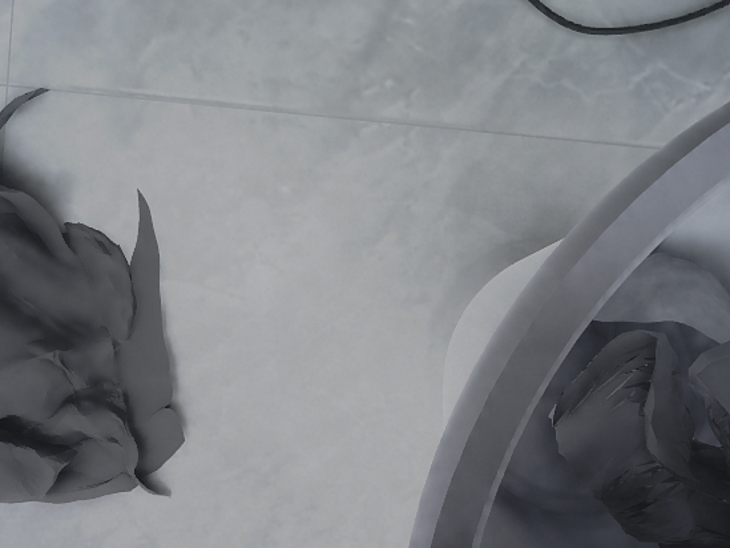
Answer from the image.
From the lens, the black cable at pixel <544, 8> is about 42 cm away.
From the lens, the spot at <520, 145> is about 42 cm away.
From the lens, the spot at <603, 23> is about 42 cm away.
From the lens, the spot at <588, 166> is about 42 cm away.
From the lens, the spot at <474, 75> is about 43 cm away.
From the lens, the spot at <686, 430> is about 20 cm away.
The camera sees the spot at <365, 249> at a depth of 43 cm.
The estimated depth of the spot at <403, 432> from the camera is 43 cm.
